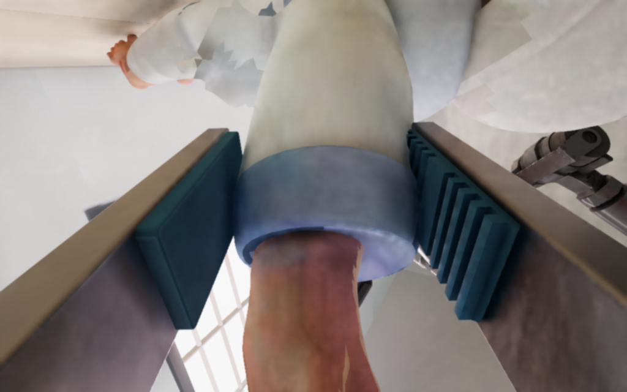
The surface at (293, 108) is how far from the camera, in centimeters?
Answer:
around 6.8cm
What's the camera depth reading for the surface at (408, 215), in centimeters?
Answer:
around 6.1cm
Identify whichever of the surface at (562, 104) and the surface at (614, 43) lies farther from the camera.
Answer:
the surface at (562, 104)
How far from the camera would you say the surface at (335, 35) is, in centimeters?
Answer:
around 8.0cm
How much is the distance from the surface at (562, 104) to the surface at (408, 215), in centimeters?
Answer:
around 12.3cm
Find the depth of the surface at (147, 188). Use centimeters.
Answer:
around 4.6cm
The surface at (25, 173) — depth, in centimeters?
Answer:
around 52.2cm
